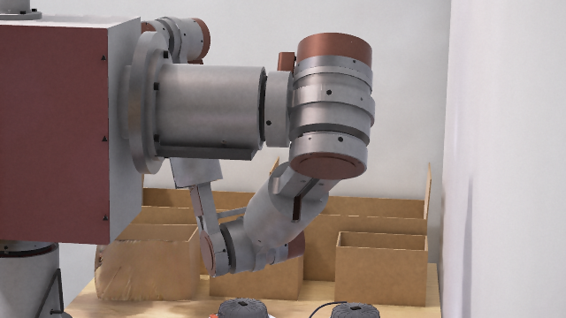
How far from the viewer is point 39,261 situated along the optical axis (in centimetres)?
138.8

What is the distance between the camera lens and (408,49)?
83.56 inches

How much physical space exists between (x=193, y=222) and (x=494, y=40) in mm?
1068

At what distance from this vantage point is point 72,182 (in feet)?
4.291

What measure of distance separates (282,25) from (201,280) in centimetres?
51.3

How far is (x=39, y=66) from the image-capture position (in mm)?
1283

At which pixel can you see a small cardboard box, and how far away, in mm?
(394, 279), 1931 mm

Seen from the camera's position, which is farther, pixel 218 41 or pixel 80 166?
pixel 218 41

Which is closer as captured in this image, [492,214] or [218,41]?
[492,214]

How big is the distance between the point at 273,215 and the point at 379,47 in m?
0.775

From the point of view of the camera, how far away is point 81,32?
49.98 inches

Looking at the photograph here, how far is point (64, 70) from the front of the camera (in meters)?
1.281

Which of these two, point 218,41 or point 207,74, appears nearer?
point 207,74

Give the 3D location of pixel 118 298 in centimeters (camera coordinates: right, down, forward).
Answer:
(-28.8, 24.3, 193.8)

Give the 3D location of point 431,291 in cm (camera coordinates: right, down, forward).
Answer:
(26.9, 24.2, 201.9)

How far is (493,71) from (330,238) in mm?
980

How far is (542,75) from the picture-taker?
28.34 inches

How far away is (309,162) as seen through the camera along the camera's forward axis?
1.303m
